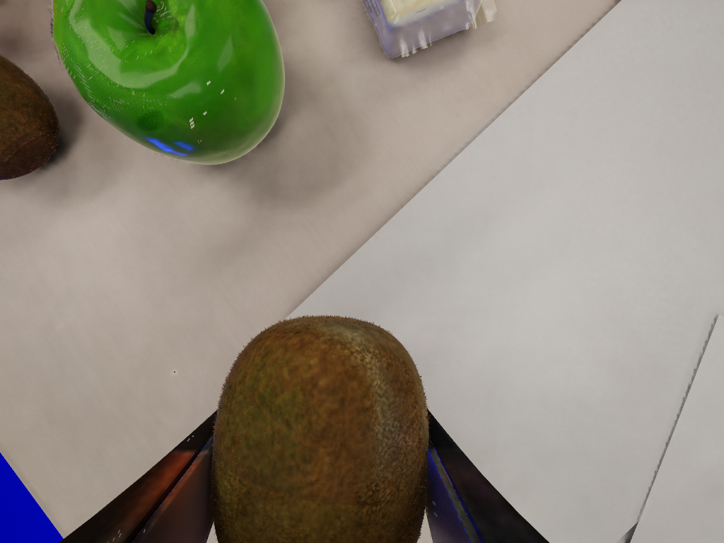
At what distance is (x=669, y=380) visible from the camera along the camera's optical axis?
0.568ft

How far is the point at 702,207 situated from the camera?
174mm

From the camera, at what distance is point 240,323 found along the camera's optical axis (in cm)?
17.7

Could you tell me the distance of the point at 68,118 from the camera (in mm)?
177

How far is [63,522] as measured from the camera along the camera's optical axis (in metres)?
0.176

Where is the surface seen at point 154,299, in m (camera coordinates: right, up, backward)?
(-0.113, -0.015, -0.177)

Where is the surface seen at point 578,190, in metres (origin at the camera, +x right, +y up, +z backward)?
(0.116, 0.043, -0.173)

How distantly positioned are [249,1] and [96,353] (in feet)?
0.607

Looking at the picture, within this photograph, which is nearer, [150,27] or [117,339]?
[150,27]

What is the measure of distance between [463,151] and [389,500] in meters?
0.161

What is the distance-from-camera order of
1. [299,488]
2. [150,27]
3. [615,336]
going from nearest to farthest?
[299,488] → [150,27] → [615,336]

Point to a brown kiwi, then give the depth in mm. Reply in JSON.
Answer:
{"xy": [351, 434], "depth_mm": 67}

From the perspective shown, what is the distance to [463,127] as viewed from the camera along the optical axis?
0.178 metres

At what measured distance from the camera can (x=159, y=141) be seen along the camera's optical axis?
12.4cm

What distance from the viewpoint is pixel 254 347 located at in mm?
81

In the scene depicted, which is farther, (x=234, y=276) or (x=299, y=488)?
(x=234, y=276)

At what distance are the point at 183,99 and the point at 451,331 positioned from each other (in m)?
0.154
